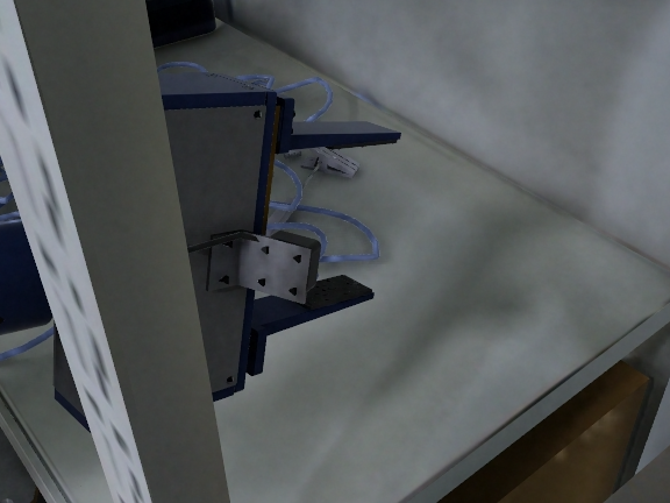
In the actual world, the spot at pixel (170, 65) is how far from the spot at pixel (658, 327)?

22.9 inches

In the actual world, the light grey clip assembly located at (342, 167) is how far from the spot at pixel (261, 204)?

16.7 inches

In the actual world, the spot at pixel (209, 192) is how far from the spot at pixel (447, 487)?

11.8 inches

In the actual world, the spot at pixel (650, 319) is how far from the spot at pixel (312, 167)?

13.6 inches

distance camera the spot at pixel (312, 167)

31.9 inches

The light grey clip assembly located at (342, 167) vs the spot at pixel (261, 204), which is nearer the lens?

the spot at pixel (261, 204)

